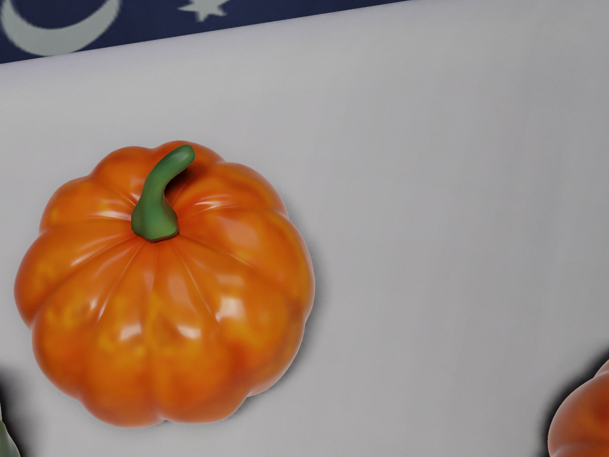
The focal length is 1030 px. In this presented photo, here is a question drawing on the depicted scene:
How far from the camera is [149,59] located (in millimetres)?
372

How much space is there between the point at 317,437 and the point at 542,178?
11.8cm

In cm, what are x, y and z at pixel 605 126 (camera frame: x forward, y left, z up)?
(35.9, -10.4, 3.5)

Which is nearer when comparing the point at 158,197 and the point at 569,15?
the point at 158,197

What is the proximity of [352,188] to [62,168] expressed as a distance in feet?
0.323

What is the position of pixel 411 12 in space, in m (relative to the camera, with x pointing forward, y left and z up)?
(0.382, -0.040, 0.080)

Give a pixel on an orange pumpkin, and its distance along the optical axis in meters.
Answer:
[202, 282], 0.274 meters

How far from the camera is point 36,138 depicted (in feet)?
1.167

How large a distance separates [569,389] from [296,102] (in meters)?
0.134

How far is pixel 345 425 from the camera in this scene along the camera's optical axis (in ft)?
1.026

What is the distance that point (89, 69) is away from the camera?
1.213ft

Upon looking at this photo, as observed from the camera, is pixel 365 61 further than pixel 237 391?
Yes

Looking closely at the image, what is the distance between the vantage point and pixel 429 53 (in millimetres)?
372

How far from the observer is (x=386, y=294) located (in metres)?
0.331

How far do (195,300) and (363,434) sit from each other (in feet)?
0.245

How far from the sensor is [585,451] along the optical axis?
0.264 meters

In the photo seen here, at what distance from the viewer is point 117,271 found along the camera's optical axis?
27.6cm
